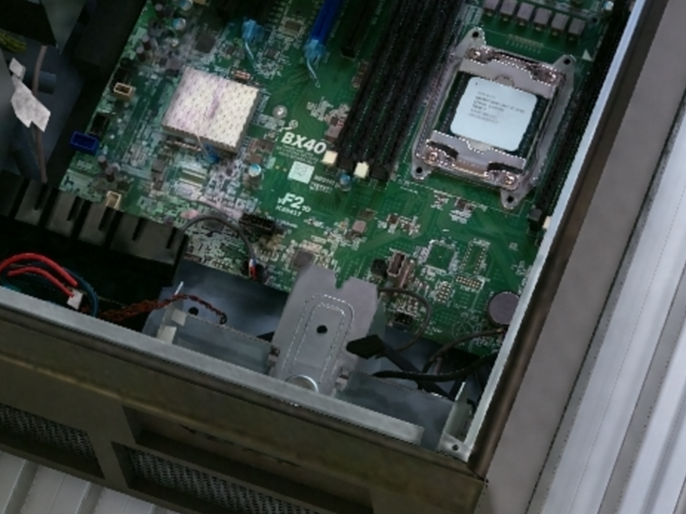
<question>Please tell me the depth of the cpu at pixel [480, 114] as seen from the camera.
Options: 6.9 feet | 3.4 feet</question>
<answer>6.9 feet</answer>
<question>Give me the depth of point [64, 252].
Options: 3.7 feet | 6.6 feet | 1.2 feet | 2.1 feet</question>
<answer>6.6 feet</answer>
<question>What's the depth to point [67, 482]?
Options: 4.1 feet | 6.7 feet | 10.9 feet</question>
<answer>6.7 feet</answer>
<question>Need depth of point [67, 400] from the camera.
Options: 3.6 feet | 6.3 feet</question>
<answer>6.3 feet</answer>
